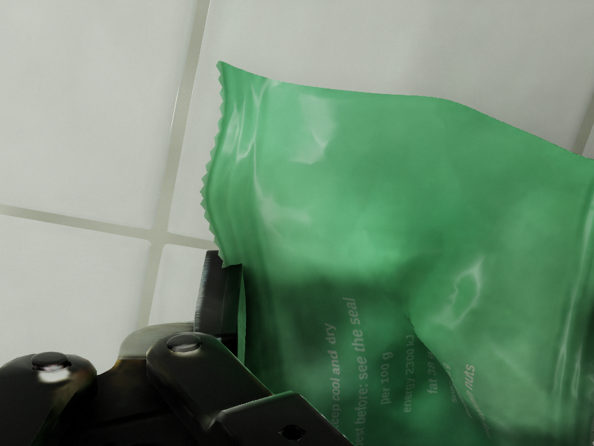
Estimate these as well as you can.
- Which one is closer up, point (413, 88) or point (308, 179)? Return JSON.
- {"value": "point (308, 179)"}
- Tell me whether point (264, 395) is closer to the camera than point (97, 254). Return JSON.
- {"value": true}
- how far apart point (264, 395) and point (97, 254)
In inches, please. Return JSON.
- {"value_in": 5.3}
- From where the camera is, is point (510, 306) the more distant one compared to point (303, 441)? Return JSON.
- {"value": true}
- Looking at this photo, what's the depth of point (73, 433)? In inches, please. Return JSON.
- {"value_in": 4.3}
